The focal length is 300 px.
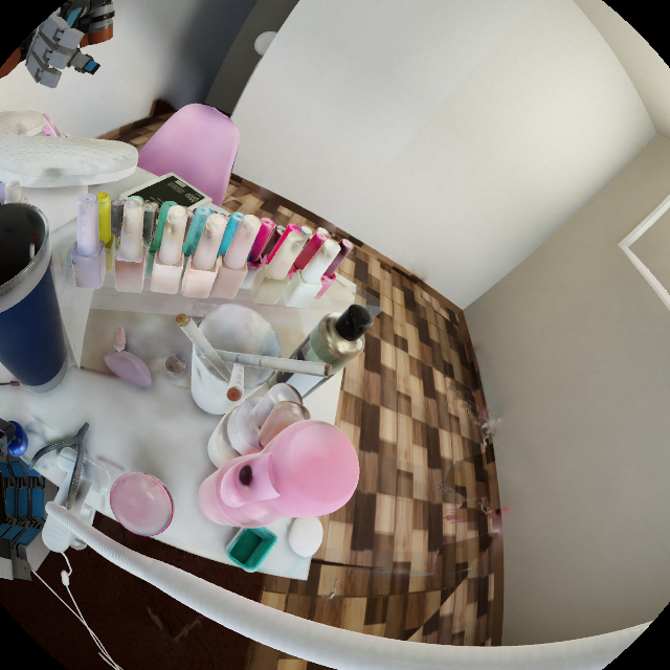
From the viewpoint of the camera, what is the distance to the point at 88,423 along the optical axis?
8.25 inches

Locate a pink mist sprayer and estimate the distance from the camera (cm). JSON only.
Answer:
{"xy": [266, 496], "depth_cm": 10.4}

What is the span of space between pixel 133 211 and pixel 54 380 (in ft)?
0.629

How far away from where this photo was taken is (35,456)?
0.153 m

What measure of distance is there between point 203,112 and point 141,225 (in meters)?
0.821

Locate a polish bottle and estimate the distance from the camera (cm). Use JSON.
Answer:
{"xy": [135, 260], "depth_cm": 18.2}

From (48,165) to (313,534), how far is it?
52.5cm

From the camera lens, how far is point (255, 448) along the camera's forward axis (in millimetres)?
193

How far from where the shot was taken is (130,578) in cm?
52.5

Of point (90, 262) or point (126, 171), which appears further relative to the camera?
point (126, 171)

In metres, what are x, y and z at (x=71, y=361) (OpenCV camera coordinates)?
(-0.281, 0.028, 0.226)

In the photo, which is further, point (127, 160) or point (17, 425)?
point (127, 160)

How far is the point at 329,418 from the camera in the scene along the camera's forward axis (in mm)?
376

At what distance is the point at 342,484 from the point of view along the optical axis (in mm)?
111

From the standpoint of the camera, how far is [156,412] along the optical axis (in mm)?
260

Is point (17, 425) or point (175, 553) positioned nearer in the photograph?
point (17, 425)

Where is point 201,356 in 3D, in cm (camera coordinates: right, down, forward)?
(-13.8, 2.2, 28.3)

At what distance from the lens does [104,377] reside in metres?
0.242

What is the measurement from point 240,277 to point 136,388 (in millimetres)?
168
